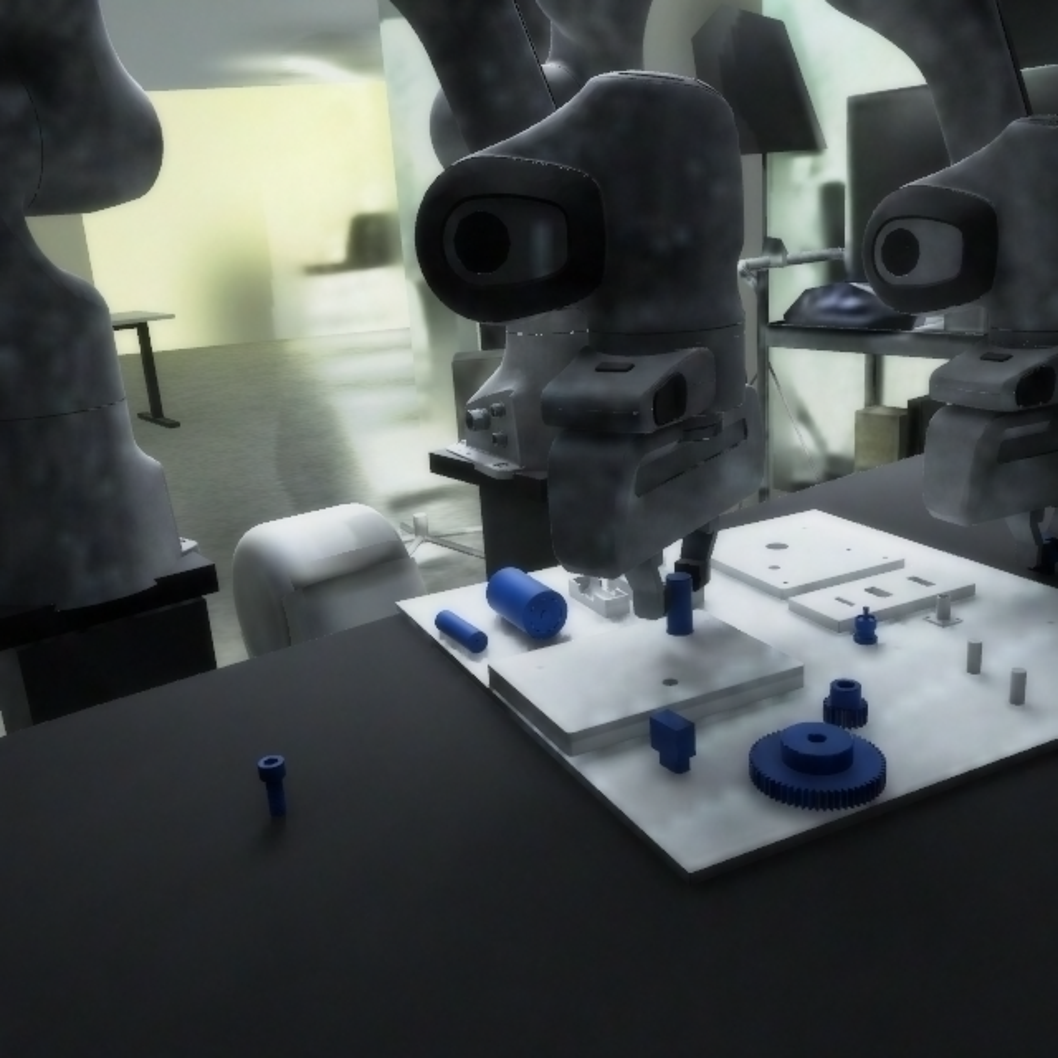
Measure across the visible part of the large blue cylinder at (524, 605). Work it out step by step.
Real size ≈ 3.2 cm
Edges: (513, 622), (540, 582)
Apparent size = √((540 − 513)² + (622 − 582)²) = 48 px
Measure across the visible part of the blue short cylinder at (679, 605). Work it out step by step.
Real size ≈ 3.9 cm
Edges: (678, 572), (680, 636)
Apparent size = √((680 − 678)² + (636 − 572)²) = 64 px
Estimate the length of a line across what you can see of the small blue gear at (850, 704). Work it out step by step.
Real size ≈ 2.3 cm
Edges: (823, 704), (867, 704)
Apparent size = 867 − 823 = 44 px
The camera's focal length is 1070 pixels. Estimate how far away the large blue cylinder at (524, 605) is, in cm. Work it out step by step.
Depth = focal length × real size / apparent size = 1070 × 3.2 / 48 = 71.3 cm
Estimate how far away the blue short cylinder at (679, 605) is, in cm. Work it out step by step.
Depth = focal length × real size / apparent size = 1070 × 3.9 / 64 = 65.2 cm
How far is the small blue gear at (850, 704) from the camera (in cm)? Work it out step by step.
Depth = focal length × real size / apparent size = 1070 × 2.3 / 44 = 55.9 cm
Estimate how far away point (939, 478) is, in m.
0.703
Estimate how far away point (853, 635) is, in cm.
65.4
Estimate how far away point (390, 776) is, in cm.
54.8
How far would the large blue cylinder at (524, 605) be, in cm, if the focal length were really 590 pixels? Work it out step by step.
Depth = focal length × real size / apparent size = 590 × 3.2 / 48 = 39.3 cm
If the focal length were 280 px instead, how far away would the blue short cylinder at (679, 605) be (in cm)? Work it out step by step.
Depth = focal length × real size / apparent size = 280 × 3.9 / 64 = 17.1 cm
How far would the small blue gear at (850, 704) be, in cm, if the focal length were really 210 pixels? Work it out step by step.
Depth = focal length × real size / apparent size = 210 × 2.3 / 44 = 11.0 cm
